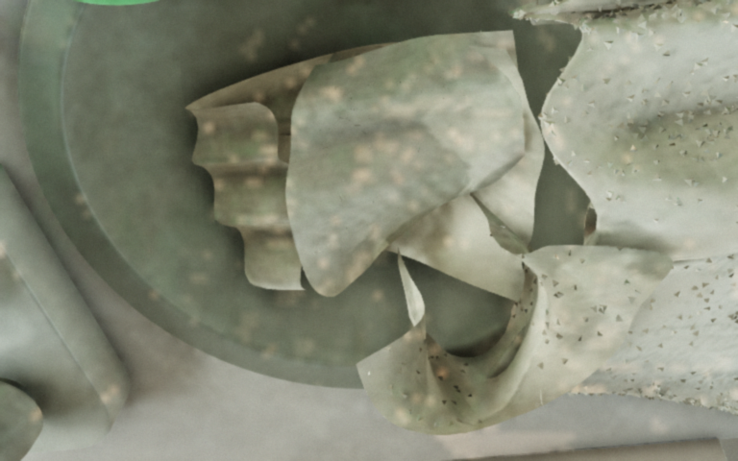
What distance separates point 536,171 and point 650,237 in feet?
0.103

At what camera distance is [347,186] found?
19.9cm

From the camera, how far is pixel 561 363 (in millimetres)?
183

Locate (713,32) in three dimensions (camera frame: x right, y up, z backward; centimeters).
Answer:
(7.1, 4.1, -15.3)

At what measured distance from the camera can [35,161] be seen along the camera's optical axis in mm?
202

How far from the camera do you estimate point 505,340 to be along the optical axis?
0.724 feet

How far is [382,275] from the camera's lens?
10.14 inches

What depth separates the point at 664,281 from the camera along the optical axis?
188mm

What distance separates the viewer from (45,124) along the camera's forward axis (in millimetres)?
195

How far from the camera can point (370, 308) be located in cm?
25.2

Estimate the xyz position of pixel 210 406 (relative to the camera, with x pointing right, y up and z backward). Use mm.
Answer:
(-55, -61, -257)

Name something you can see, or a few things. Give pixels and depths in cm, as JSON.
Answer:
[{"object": "crumpled beige-grey towel", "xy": [662, 134], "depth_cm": 16.7}]

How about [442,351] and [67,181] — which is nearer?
[67,181]

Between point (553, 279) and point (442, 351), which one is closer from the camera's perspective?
point (553, 279)

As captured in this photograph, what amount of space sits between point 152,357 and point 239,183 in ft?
0.215

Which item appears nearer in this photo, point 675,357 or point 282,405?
point 675,357

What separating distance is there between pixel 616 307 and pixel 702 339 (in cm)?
5.3

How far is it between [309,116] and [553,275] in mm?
78
